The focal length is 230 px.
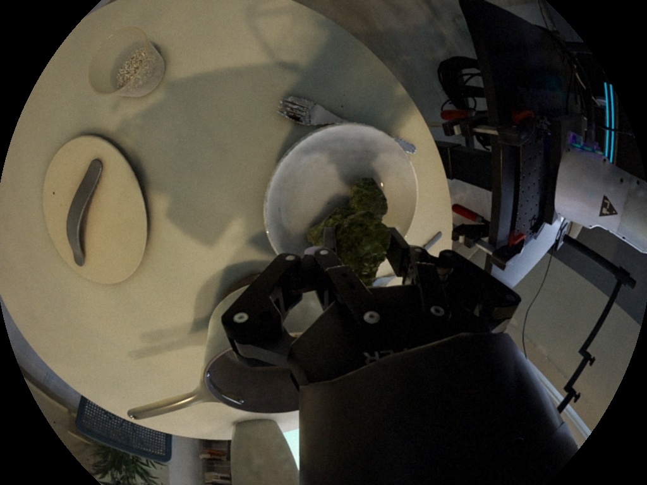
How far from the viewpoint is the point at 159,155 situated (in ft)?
0.639

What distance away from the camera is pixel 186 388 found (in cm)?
36.7

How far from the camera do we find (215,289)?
0.288 m

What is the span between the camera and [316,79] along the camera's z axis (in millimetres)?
210

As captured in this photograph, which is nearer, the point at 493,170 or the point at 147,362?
the point at 493,170

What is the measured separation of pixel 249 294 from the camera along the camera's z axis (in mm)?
91

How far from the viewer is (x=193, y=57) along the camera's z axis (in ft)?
0.517

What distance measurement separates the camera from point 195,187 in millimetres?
225

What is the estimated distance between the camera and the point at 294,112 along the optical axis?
222mm

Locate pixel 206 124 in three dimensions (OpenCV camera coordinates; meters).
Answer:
(-0.126, -0.128, 0.199)

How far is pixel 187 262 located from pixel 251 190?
12.9 cm

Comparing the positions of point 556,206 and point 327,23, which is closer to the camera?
point 327,23

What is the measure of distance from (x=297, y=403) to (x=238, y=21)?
518 mm

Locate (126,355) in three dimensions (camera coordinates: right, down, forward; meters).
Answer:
(-0.390, 0.223, 0.286)

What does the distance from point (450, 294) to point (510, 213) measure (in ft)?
0.989

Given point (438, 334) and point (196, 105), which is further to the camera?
point (196, 105)

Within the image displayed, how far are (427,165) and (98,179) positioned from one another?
43.4 centimetres
